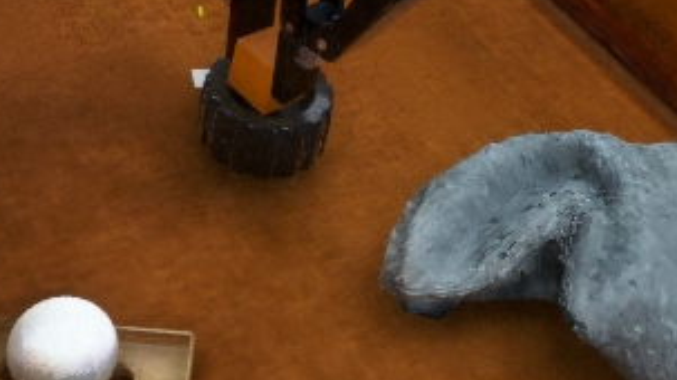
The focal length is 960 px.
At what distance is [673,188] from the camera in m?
0.379

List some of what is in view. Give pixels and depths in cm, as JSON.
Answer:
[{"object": "small orange block", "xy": [251, 54], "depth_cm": 41.9}]

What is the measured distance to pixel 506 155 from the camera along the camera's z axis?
39.8 centimetres

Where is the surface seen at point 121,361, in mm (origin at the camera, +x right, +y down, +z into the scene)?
(-80, 63, 362)

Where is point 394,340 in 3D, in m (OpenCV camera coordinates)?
(0.023, 0.062, 0.394)

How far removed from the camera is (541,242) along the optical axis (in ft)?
1.211

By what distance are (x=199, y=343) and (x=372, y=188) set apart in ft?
0.386

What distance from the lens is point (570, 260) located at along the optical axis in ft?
1.211

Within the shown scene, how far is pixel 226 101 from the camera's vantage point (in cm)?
42.5

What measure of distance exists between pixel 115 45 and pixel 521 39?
0.769 ft

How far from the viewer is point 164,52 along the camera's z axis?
1.594 feet

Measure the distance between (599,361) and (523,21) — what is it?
9.79 inches

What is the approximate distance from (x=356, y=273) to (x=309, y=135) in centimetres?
6.6

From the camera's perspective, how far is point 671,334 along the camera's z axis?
0.351 metres

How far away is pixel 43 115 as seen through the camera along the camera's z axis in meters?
0.442
